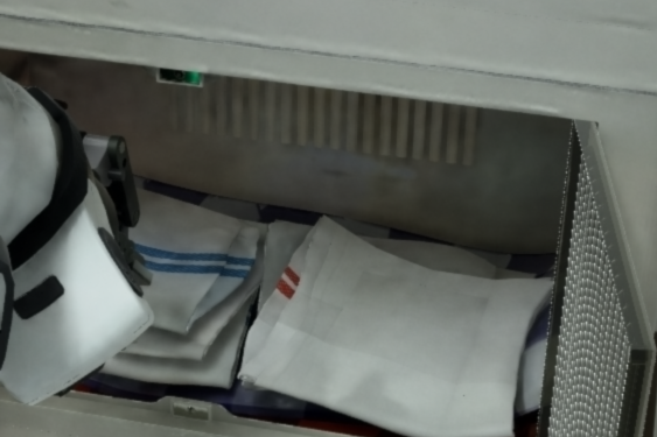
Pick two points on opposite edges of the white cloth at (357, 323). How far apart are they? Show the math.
True span: about 14.8 cm
Edge pixels: (268, 299), (517, 368)
Apparent span = sqrt((517 - 268)^2 + (368 - 299)^2) = 258 px
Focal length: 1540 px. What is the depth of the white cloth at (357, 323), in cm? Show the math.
Depth = focal length * true span / apparent span = 1540 * 14.8 / 258 = 88.3 cm
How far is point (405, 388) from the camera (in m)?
0.832
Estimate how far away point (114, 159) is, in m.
0.741
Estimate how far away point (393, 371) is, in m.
0.839
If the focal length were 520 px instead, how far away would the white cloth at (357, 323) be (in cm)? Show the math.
Depth = focal length * true span / apparent span = 520 * 14.8 / 258 = 29.8 cm
